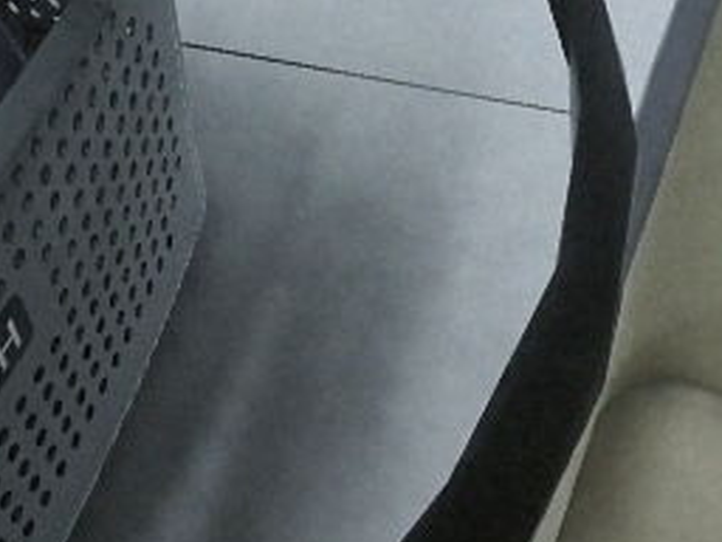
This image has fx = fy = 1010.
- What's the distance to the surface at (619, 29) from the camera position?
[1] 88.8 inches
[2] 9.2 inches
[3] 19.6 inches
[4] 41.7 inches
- 3
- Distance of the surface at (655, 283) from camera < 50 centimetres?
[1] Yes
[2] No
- 1
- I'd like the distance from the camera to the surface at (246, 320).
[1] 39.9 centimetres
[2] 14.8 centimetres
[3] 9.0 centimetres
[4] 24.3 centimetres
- 1
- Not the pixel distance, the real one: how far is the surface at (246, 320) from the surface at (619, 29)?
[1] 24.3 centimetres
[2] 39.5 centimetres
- 1
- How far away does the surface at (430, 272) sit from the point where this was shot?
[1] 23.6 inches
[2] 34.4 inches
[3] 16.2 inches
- 3
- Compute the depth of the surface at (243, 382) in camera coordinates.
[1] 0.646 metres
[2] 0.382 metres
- 2
